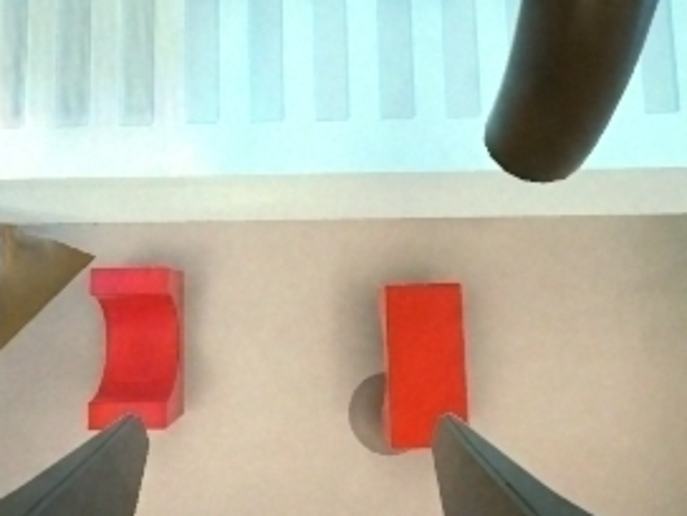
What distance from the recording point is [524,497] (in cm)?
7.9

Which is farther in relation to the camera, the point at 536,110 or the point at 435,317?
the point at 435,317

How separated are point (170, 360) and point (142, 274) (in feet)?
0.13

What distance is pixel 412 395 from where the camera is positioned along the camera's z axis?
218 mm

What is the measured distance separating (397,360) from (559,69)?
165mm

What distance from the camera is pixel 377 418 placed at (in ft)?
0.80

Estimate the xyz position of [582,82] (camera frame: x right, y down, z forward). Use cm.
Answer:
(2.6, -1.9, 6.4)

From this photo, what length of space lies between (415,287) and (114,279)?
11.4cm

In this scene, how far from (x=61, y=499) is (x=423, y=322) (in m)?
0.16

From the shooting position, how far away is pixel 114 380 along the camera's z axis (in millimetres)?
224

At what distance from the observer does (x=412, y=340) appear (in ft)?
0.72

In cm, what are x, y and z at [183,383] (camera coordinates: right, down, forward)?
(-6.7, 5.2, 23.9)

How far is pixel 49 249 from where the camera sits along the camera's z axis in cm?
24.2

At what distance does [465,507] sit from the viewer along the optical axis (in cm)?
10.0

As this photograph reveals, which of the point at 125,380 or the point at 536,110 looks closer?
the point at 536,110

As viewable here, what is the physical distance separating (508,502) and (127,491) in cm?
6.7

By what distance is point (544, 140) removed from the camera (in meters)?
0.07

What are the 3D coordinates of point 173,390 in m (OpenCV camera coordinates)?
(-0.066, 0.051, 0.221)

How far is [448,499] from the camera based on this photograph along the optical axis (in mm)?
110
